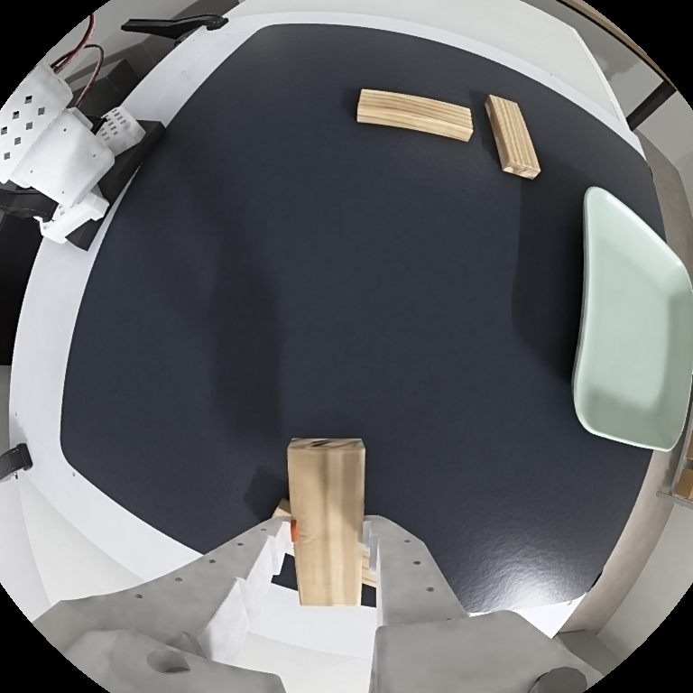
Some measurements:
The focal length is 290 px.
Q: Looking at this photo, what's the depth of the wooden block @ (333, 472)?
A: 2.9 in.
Q: please estimate depth for the spot at pixel (36, 443)
A: 4.8 in.
Q: In this picture, how far from the camera is the spot at pixel (576, 338)?
A: 4.7 in.
Q: is the light green plate @ (648, 398) closer than 2 in to the camera
A: No.
